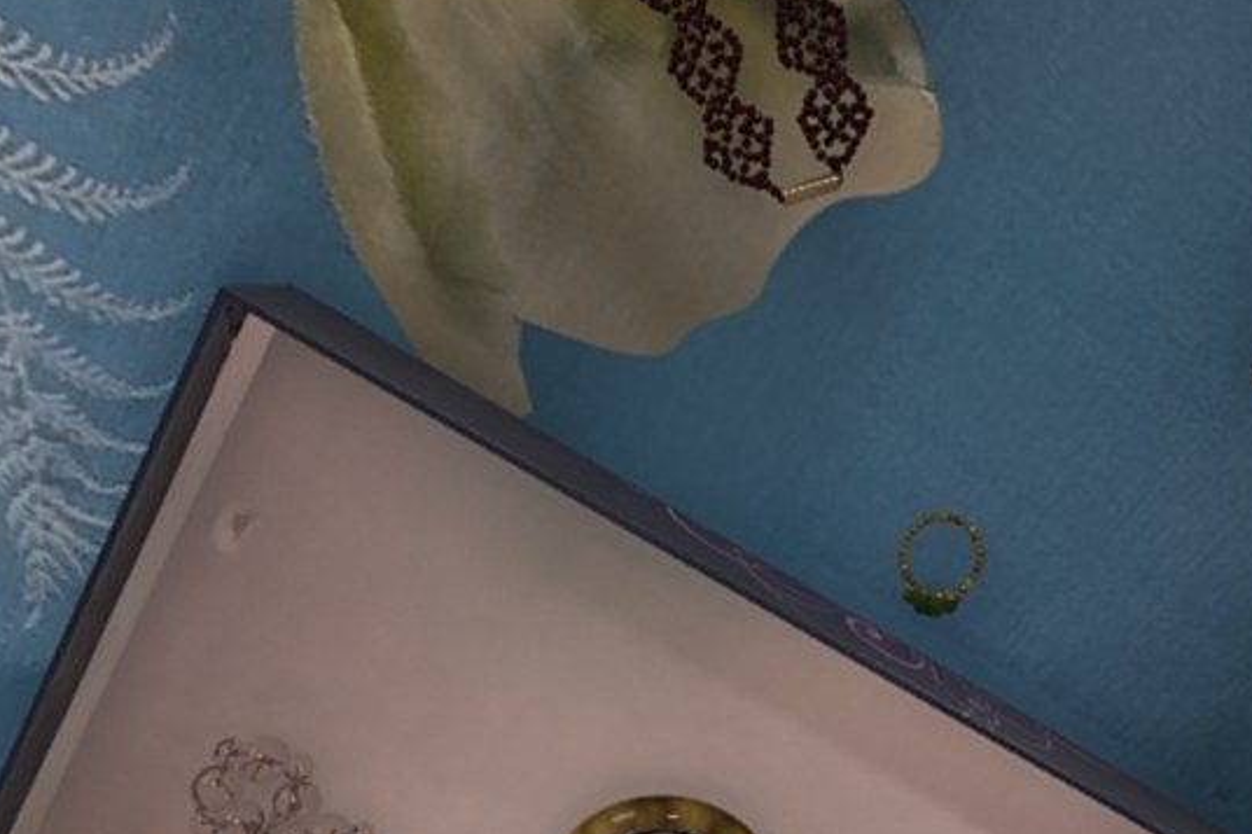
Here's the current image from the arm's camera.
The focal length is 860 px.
In terms of distance to the camera, between the clear bead bracelet near 255,762 and the dark red beaded bracelet near 715,47 the larger belongs to the clear bead bracelet.
To grasp the gold bead ring near 951,599, the gripper must open about 21 mm.
